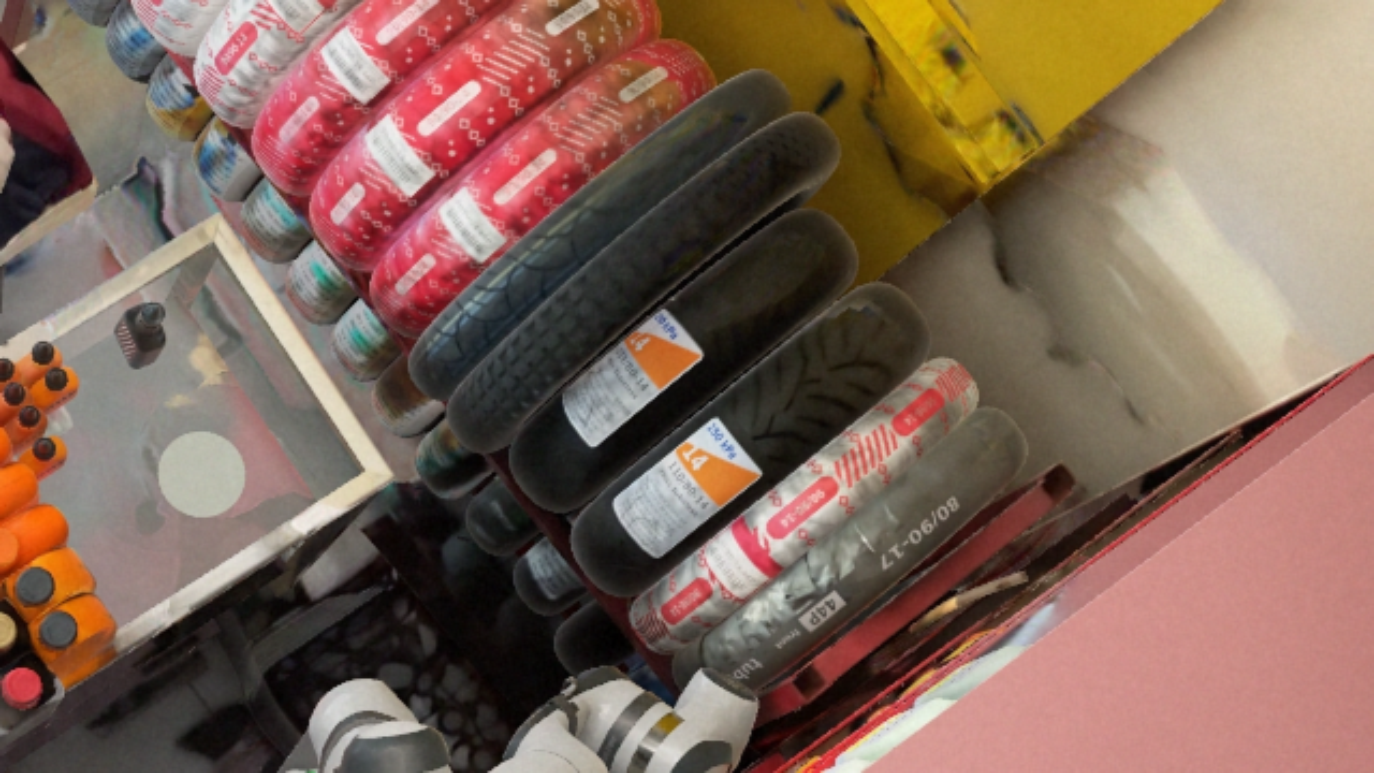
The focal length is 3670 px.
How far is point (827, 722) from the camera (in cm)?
466.4
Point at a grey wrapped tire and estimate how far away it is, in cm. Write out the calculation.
Position in the image: (930, 490)
Edges: (828, 532), (880, 595)
Size in pixels = √((880 − 828)² + (595 − 532)²) = 82 px
Real size ≈ 9.4 cm
Depth = focal length × real size / size in pixels = 3670 × 9.4 / 82 = 420.7 cm
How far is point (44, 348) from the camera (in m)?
4.10
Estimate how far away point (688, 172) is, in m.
4.25
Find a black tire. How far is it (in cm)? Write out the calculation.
Position in the image: (698, 134)
Edges: (412, 379), (775, 75)
Size in pixels = √((775 − 412)² + (379 − 75)²) = 473 px
Real size ≈ 56.6 cm
Depth = focal length × real size / size in pixels = 3670 × 56.6 / 473 = 439.2 cm
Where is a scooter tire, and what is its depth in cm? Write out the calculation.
Position in the image: (769, 413)
Edges: (584, 573), (914, 305)
Size in pixels = √((914 − 584)² + (573 − 305)²) = 425 px
Real size ≈ 51.4 cm
Depth = focal length × real size / size in pixels = 3670 × 51.4 / 425 = 443.9 cm
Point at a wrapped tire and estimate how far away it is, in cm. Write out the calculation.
Position in the image: (911, 434)
Edges: (642, 640), (969, 373)
Size in pixels = √((969 − 642)² + (640 − 373)²) = 422 px
Real size ≈ 50.9 cm
Depth = focal length × real size / size in pixels = 3670 × 50.9 / 422 = 442.7 cm
